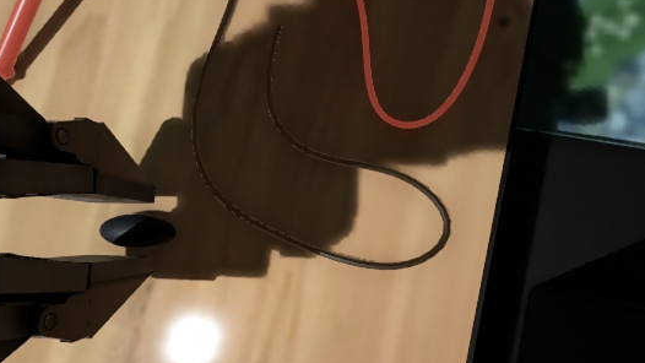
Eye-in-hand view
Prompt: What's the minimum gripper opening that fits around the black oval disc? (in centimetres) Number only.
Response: 1.3

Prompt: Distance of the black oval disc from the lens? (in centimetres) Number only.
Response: 16.5

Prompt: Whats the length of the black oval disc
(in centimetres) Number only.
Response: 3.1

